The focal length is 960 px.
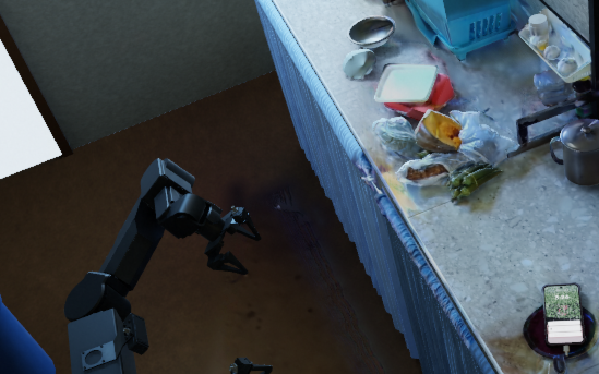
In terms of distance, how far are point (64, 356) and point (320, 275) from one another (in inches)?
40.85

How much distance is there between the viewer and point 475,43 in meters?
2.834

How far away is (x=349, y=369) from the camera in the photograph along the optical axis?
3.337 meters

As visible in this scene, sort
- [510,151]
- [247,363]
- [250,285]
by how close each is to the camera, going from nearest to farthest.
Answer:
1. [247,363]
2. [510,151]
3. [250,285]

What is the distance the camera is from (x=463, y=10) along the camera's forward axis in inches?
108.86

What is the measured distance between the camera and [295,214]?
13.031ft

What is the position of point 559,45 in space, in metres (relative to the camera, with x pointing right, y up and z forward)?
(0.693, 0.379, 2.573)

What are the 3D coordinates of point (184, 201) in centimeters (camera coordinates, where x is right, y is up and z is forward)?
(-25.3, -3.1, 211.5)

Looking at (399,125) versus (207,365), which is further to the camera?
(207,365)

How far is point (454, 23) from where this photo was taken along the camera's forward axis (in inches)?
109.79

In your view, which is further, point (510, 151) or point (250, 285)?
point (250, 285)

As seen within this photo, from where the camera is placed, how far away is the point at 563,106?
2.461 m

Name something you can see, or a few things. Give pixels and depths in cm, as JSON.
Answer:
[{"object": "brown food", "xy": [416, 176], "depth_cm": 249.4}, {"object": "steel mug", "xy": [582, 175], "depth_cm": 236.1}, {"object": "white rectangular container", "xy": [414, 76], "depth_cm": 276.1}, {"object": "smartphone", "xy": [554, 296], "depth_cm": 214.7}, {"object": "orange-yellow food", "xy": [442, 127], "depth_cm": 253.5}]

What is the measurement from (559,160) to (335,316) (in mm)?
1323

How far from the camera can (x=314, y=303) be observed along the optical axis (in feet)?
11.785

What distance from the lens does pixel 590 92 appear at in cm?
250.8

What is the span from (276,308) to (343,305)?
25.8 cm

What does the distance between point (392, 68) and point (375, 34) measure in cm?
30.0
